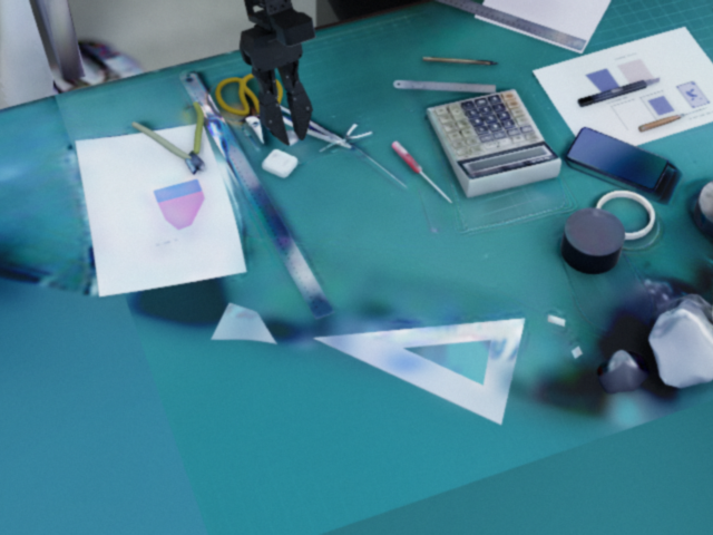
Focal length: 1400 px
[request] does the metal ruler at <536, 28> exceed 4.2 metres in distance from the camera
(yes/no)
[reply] No
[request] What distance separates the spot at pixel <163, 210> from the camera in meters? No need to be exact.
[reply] About 2.2 metres
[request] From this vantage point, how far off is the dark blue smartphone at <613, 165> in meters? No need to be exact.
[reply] About 2.2 metres
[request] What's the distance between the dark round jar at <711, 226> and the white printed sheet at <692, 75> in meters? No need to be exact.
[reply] About 0.3 metres
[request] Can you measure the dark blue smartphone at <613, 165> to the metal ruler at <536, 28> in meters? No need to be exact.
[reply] About 0.3 metres
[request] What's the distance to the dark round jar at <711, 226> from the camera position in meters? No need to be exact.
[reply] About 2.2 metres
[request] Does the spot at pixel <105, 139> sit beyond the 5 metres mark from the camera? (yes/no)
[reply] No
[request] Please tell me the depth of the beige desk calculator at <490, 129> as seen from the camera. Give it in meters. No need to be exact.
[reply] About 2.3 metres
